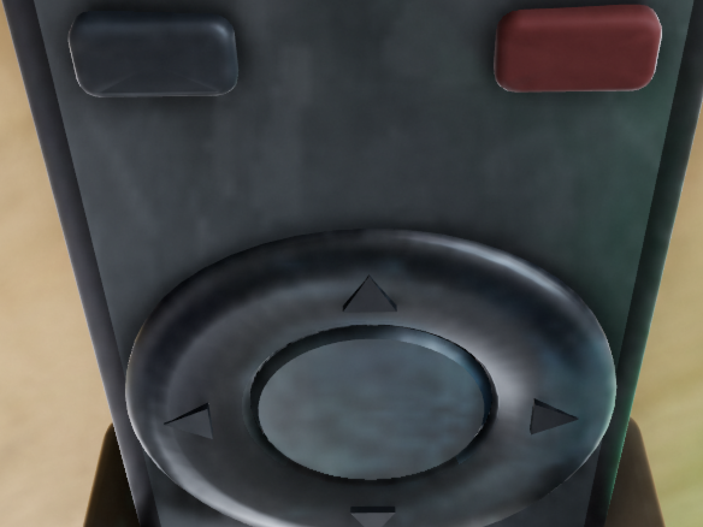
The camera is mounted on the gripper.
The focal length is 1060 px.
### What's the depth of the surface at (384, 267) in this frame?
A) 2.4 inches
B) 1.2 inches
A

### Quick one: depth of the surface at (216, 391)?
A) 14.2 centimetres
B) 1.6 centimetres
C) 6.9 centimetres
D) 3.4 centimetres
C

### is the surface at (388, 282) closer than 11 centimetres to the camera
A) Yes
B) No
A

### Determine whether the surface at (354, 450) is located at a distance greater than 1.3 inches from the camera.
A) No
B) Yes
B

